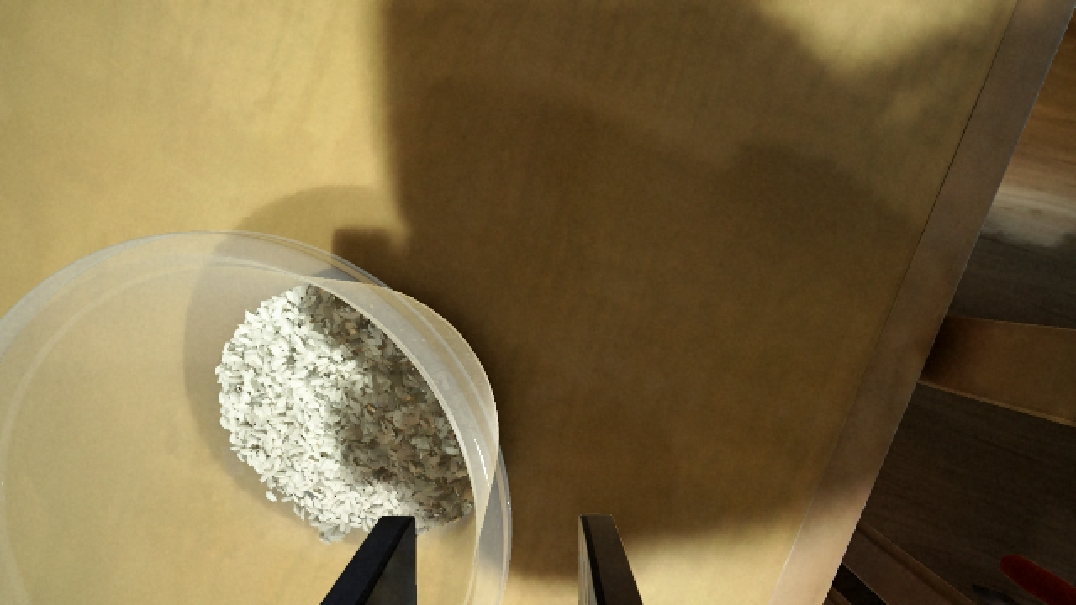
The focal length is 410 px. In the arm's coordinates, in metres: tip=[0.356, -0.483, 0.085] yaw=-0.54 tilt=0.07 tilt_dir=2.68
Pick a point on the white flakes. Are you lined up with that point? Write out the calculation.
White flakes: at (246, 380)
Going straight down, the gripper lands at: (502, 547)
Offset right in the picture ≈ -0.110 m
Offset up in the picture ≈ 0.019 m
Picture right, in the arm's axes = (cos(yaw), sin(yaw)) = (cos(-0.54), sin(-0.54)) = (0.858, -0.514)
Picture up, in the arm's axes = (-sin(yaw), cos(yaw)) = (0.514, 0.858)
Move = offset right × picture right + offset up × picture up = -0.110 × (0.858, -0.514) + 0.019 × (0.514, 0.858) = (-0.085, 0.073) m
New position = tip + move = (0.356, -0.483) + (-0.085, 0.073) = (0.271, -0.410) m
Distance to move = √((-0.085)² + 0.073²) = 0.112 m
Lined up (within 0.02 m)? 0.112 ≥ 0.02, so no
